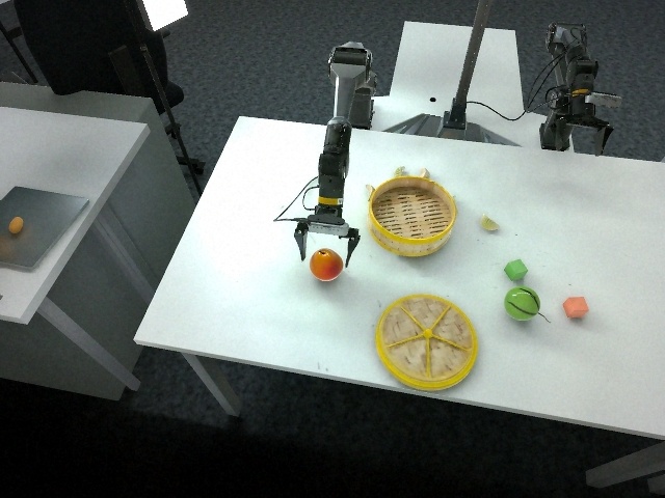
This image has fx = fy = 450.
(1) how far past the orange pear at (x=321, y=268) is the point at (x=316, y=422), depth-wise
[centimeters] No need to be exact.
Solution: 58 centimetres
(2) does the camera sit more than 200 centimetres from the bamboo steamer lid at (x=417, y=351)
Answer yes or no.
Solution: No
(3) how far is it the point at (x=559, y=242) to the orange pear at (x=321, y=268)
[centimeters] No need to be exact.
Solution: 62 centimetres
(4) how far is the point at (x=360, y=220) from the bamboo steamer lid at (x=417, y=351) in real life
[centimeters] No need to be exact.
Solution: 40 centimetres
(5) At what distance from the camera does the orange cube at (x=577, y=308) appear? [centimeters] No need to be exact.
Solution: 99 centimetres
